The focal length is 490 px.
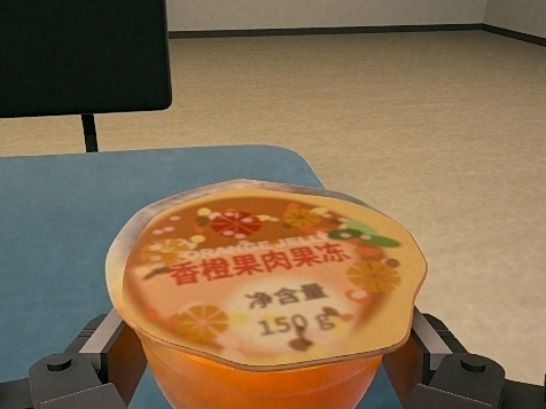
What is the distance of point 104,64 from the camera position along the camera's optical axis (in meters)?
1.099

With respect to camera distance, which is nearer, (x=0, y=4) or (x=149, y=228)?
(x=149, y=228)

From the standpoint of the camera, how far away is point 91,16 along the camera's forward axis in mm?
1044

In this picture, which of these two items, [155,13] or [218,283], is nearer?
[218,283]

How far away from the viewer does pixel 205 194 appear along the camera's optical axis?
0.172m

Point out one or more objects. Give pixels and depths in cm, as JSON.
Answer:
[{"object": "orange jelly cup", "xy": [283, 306], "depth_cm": 12.0}]

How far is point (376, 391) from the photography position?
235 mm

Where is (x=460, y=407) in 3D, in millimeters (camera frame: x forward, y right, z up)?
(83, 30, -33)

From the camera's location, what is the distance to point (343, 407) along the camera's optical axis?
122 millimetres

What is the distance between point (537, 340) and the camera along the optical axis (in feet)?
4.389

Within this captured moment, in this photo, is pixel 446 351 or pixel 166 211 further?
pixel 166 211

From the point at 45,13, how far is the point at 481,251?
1.497m

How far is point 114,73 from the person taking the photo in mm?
1114

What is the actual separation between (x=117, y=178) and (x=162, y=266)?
317 mm

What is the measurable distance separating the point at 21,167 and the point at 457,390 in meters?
0.444

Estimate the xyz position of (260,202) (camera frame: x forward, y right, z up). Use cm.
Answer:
(16.7, -0.4, 0.1)

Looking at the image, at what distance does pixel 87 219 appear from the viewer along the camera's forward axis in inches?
14.33

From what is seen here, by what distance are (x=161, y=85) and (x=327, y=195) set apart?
1058mm
